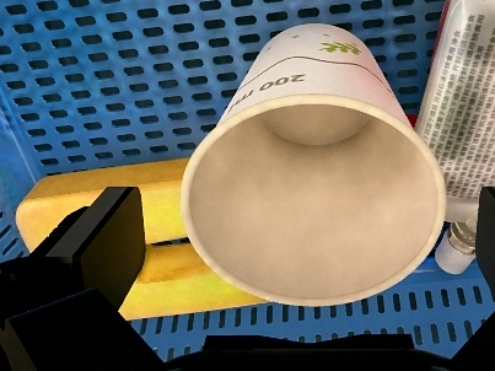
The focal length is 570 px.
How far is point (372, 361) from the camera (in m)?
0.080
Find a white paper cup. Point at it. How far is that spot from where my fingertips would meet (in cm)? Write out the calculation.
Where the fingertips would meet: at (312, 210), depth ≈ 15.2 cm
White paper cup: at (331, 215), depth ≈ 20.2 cm
Forward = object depth - fingertip depth = 20.2 - 15.2 = 5.0 cm
Right of the fingertips ≈ 0.5 cm
Down from the fingertips ≈ 0.9 cm
Total distance = √(forward² + right² + down²) = √(5.0² + 0.5² + 0.9²) = 5.1 cm
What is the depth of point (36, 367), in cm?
6.9
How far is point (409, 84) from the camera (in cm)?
22.6
